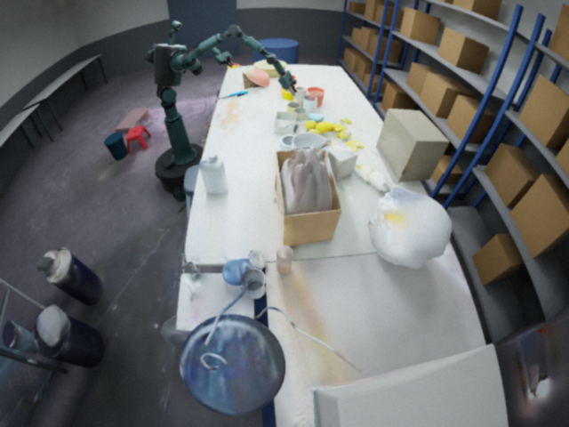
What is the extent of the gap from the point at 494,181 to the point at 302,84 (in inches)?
69.93

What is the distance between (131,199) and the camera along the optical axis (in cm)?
213.7

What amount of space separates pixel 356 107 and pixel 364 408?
186.4cm

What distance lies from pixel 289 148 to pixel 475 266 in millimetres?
1815

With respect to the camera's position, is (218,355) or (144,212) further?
(144,212)

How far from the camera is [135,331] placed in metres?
1.40

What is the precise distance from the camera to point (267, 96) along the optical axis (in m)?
1.78

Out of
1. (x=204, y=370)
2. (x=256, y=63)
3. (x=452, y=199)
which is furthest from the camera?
(x=256, y=63)

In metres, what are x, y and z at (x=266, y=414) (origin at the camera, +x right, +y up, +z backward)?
(-0.057, -0.630, -0.600)

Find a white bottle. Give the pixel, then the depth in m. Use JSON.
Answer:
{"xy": [216, 173], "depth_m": 1.035}

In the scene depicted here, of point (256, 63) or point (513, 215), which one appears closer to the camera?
point (513, 215)

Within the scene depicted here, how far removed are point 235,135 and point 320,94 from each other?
67.6 centimetres

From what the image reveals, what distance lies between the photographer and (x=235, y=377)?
0.58m

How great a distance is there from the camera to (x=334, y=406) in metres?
0.33

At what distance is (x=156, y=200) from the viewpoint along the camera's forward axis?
2135mm

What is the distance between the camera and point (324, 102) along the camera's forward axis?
1.74m

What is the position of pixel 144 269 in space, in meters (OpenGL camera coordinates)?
(-1.101, -0.444, -1.704)

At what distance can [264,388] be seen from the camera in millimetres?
577
